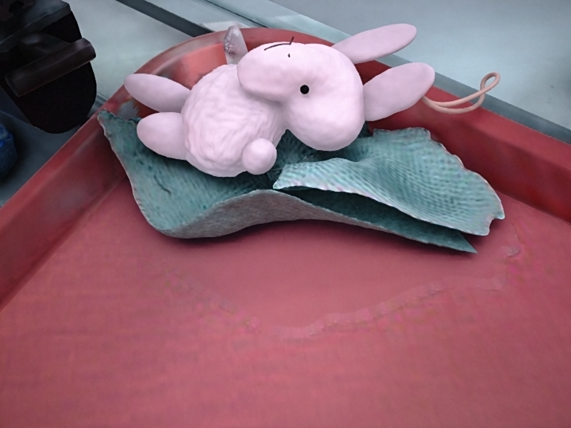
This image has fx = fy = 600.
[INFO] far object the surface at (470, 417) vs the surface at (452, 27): the surface at (452, 27)
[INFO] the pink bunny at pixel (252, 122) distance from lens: 19.2 centimetres
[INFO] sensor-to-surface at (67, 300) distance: 20.3 centimetres
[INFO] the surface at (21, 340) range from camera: 19.7 centimetres
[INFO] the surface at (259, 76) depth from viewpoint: 18.3 centimetres
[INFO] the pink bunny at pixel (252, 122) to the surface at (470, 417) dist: 11.2 centimetres
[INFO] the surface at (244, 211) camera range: 18.9 centimetres
